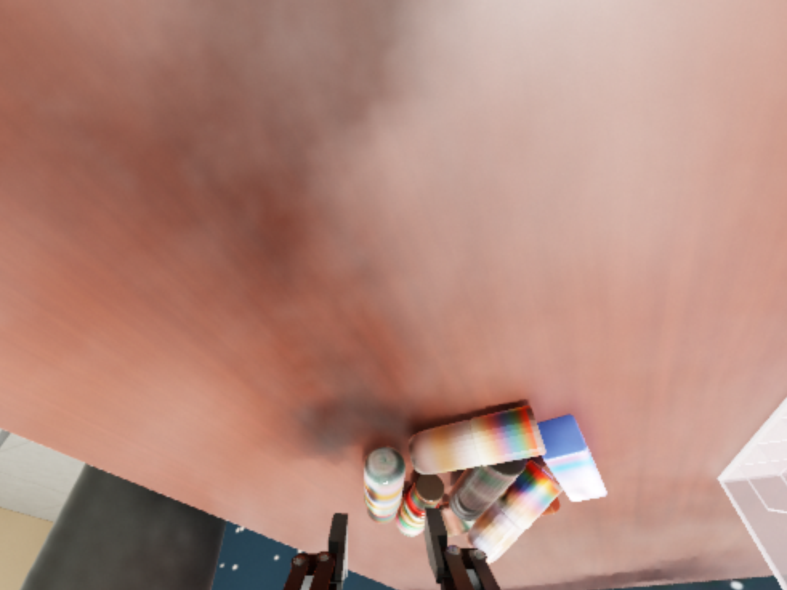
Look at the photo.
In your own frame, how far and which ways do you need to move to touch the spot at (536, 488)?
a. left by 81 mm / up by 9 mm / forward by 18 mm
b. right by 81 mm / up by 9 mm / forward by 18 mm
b
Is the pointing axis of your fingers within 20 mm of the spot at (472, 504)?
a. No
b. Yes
a
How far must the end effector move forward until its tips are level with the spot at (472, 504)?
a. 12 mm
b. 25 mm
b
